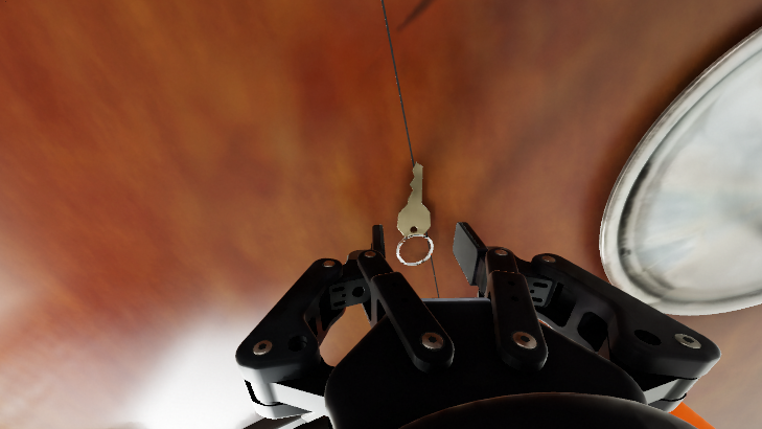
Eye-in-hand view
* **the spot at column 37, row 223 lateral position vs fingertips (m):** left by 0.253
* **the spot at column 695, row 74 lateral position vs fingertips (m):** right by 0.137
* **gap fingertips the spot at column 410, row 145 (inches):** 2.1
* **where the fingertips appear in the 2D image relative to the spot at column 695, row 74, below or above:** below
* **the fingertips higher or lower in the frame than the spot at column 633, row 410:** higher
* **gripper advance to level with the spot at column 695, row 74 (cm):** 1.2
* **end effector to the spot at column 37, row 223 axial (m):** 0.012
